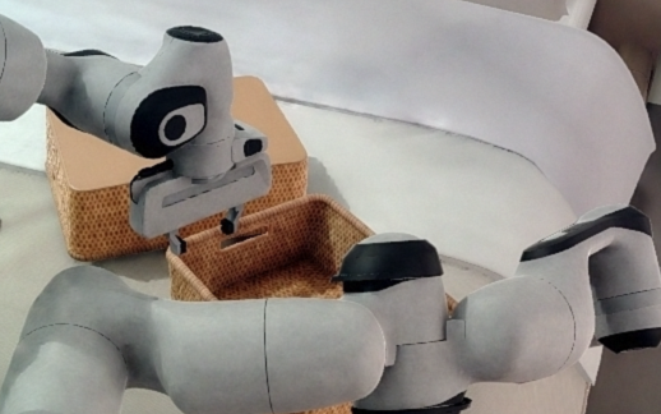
How far away does the surface at (564,387) sit from the point where this was shot?
Answer: 1.90 m
i need the depth for the surface at (286,376)
Answer: 1.02 m
how far away is the surface at (655,262) from the camera in this shot
Answer: 1.38 m
What's the distance from my viewpoint to the surface at (588,53)?
Answer: 2.51 m
Could you estimate how far the surface at (608,147) is from the camera?
Answer: 2.41 m
For the surface at (308,88) and the surface at (292,252), which is farther from the camera?
Answer: the surface at (308,88)
How far is the surface at (608,147) away from the surface at (292,252)?
Answer: 0.92 m
